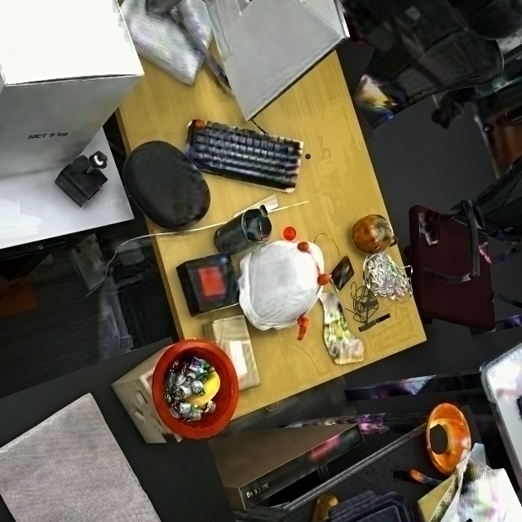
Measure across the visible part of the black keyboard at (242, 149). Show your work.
True size: about 13.6 cm
Endpoints: (236, 180), (247, 128)
Size in the image = sqrt((247 - 236)^2 + (180 - 128)^2) = 53 px
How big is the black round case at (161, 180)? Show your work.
True size: about 20.4 cm
Endpoints: (134, 149), (197, 222)
Size in the image = sqrt((197 - 134)^2 + (222 - 149)^2) = 96 px
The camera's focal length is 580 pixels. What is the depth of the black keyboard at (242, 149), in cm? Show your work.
Distance from the camera = focal length * true size / size in the image = 580 * 13.6 / 53 = 148.8 cm
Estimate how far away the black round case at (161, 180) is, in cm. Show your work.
Distance from the camera = focal length * true size / size in the image = 580 * 20.4 / 96 = 123.2 cm
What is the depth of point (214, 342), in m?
1.234
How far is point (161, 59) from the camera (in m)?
1.372
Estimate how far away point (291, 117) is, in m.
1.610
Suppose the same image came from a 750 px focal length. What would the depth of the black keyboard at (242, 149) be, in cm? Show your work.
Distance from the camera = focal length * true size / size in the image = 750 * 13.6 / 53 = 192.5 cm
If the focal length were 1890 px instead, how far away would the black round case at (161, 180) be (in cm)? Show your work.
Distance from the camera = focal length * true size / size in the image = 1890 * 20.4 / 96 = 401.6 cm
